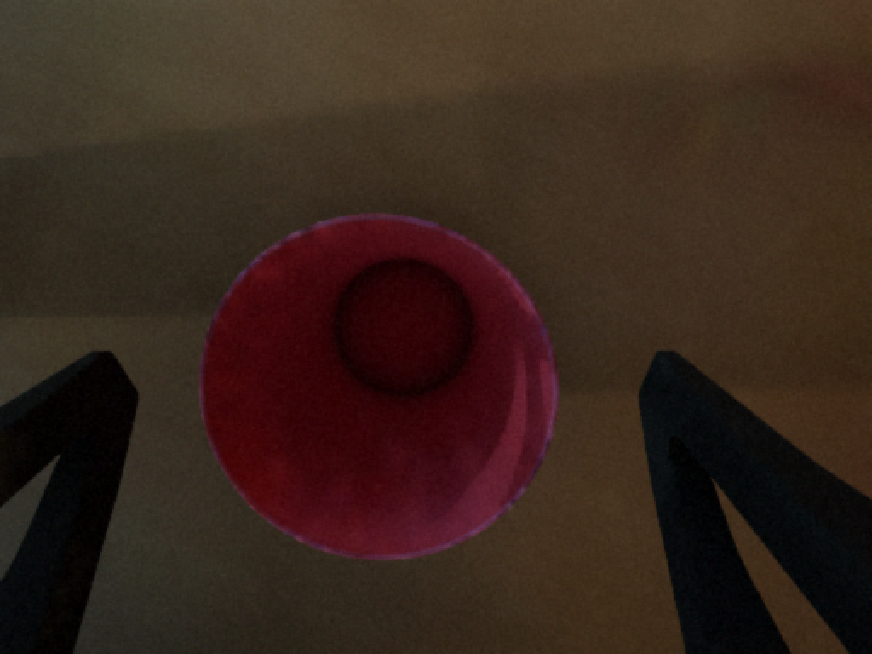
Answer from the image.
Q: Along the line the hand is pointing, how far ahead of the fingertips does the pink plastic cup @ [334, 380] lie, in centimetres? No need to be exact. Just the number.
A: 5
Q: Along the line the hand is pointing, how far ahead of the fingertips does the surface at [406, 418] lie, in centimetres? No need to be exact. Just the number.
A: 4
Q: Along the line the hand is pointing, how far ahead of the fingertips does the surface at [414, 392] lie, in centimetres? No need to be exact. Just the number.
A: 6
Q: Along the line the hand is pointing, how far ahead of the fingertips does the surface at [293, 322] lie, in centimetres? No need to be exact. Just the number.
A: 4
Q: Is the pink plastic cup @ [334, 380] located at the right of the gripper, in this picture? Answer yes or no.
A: No
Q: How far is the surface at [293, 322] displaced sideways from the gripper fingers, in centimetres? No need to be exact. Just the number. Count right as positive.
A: -3
